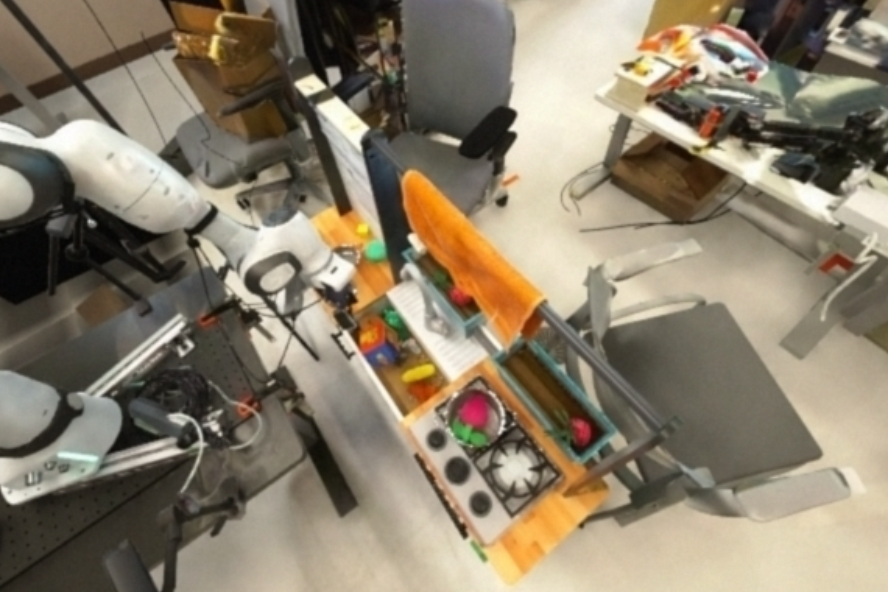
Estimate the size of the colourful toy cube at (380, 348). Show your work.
Actual span ~ 11.1 cm
Endpoints: (371, 325), (387, 364)
Span in the image = sqrt((387 - 371)**2 + (364 - 325)**2) = 42 px
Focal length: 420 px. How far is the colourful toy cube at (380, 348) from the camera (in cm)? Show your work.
Distance = focal length * actual span / span in the image = 420 * 11.1 / 42 = 111.0 cm
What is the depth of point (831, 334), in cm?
160.8
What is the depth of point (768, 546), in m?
1.271
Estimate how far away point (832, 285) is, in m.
1.708
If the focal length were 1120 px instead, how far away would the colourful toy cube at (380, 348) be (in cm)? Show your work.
Distance = focal length * actual span / span in the image = 1120 * 11.1 / 42 = 296.0 cm
